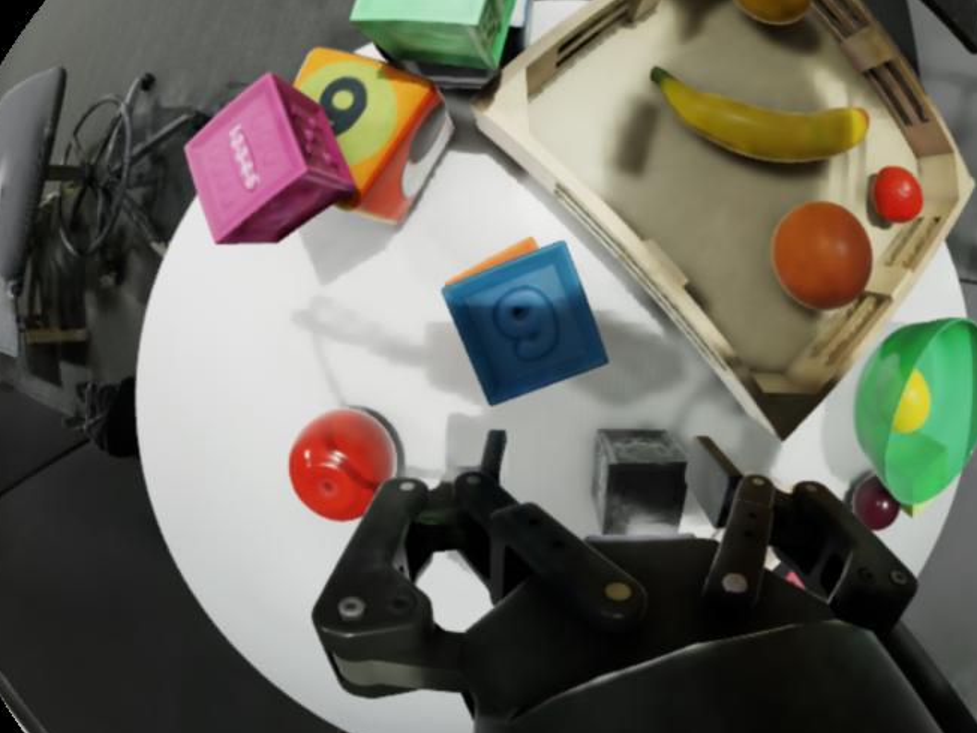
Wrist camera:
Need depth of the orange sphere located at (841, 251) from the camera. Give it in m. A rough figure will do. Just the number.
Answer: 0.18
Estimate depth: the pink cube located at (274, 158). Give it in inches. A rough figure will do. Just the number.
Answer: 5
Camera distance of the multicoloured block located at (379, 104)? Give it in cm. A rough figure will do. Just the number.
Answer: 16
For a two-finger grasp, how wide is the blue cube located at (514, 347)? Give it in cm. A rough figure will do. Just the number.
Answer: 5
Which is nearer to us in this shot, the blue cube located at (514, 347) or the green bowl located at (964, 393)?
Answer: blue cube
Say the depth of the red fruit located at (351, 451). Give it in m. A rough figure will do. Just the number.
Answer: 0.24
